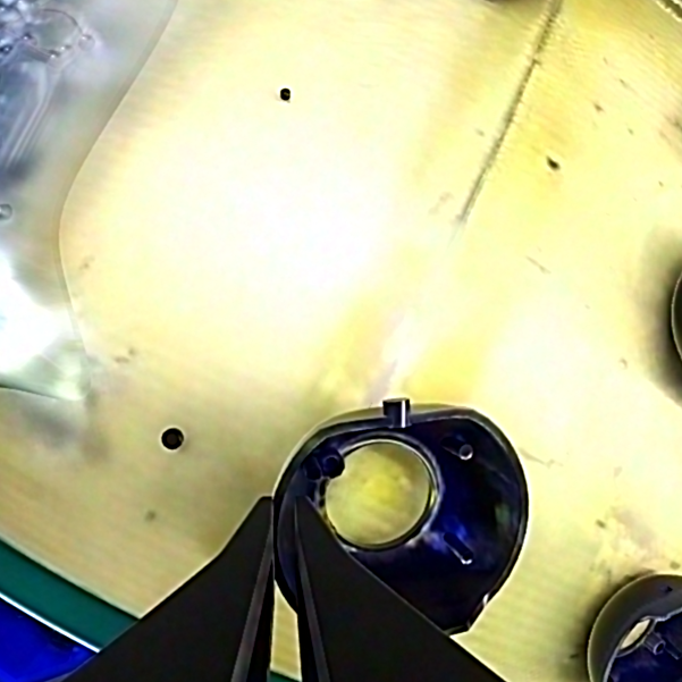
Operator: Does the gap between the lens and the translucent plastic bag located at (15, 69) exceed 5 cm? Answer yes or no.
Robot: Yes.
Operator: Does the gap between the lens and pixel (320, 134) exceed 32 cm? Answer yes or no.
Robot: No.
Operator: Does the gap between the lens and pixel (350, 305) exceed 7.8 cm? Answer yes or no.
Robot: Yes.
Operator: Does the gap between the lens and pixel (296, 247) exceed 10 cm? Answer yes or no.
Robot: Yes.
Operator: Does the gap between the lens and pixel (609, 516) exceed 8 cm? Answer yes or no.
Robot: Yes.
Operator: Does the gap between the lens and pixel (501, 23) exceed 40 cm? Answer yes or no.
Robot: No.
